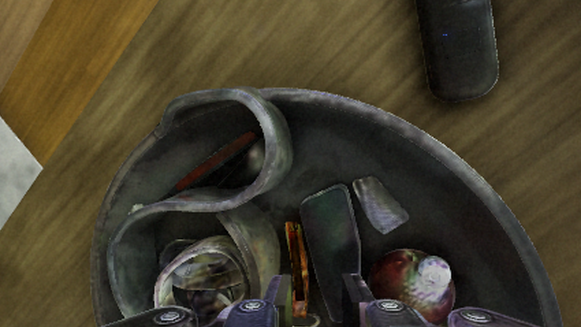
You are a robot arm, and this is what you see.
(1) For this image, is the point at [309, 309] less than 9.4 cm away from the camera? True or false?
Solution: False.
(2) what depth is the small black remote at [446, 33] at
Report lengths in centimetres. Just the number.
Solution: 15
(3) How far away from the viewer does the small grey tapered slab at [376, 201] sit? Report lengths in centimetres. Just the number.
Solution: 17
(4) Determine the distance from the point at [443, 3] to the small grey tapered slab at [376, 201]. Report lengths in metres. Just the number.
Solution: 0.11
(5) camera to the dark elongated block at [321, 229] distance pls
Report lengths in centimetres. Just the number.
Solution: 17
